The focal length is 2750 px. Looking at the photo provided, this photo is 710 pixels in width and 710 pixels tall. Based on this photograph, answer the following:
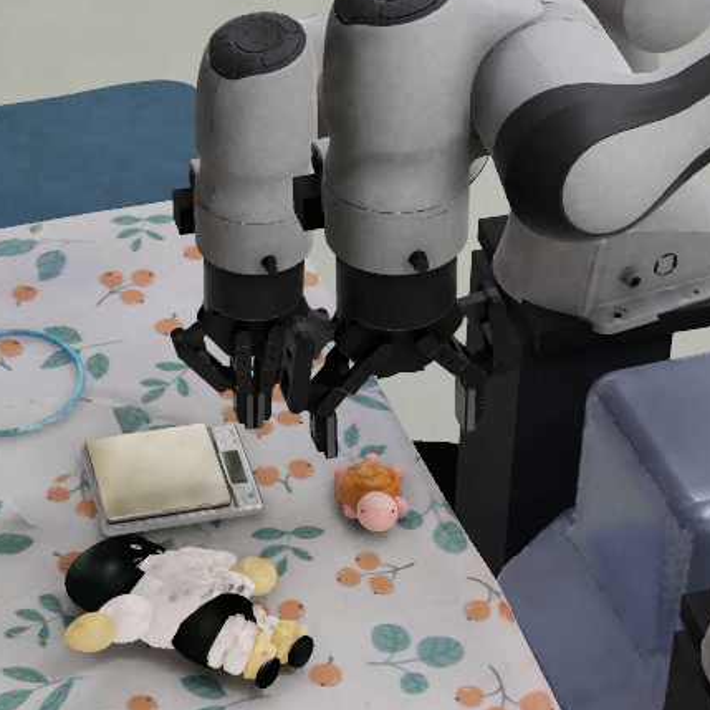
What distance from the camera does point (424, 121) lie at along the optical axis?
1577 millimetres

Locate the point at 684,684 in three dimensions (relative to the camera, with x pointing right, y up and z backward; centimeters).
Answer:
(24.9, -24.9, -207.2)

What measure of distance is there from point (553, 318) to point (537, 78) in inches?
31.37

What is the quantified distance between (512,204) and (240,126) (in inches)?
16.07

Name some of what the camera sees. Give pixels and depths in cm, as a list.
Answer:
- black white plush toy [194,588]: 200.1 cm
- orange turtle toy [376,500]: 213.1 cm
- silver scale [209,487]: 216.3 cm

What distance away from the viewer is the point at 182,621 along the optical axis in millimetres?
1994

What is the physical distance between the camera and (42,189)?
250.3 centimetres

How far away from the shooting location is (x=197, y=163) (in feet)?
6.776

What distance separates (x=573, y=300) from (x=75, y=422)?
43.6 cm

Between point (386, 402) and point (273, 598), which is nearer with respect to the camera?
point (273, 598)

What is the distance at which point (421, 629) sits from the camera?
2.068m

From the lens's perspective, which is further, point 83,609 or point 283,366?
point 83,609

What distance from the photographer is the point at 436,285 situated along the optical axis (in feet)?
5.462

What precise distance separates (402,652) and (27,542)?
31.1 cm

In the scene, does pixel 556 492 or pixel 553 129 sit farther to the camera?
pixel 556 492

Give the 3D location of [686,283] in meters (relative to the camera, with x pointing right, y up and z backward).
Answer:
(0.287, 0.062, -2.375)

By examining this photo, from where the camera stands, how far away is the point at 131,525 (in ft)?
7.008

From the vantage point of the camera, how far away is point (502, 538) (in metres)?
2.496
